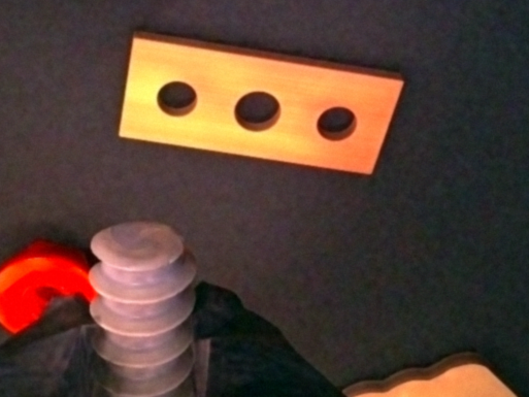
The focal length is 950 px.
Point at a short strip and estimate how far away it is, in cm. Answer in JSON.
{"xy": [371, 97], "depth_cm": 24.7}
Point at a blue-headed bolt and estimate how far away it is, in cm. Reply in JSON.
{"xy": [134, 362], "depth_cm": 10.0}
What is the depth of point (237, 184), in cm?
27.1
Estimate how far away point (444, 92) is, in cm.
25.1
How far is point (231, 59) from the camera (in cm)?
24.1
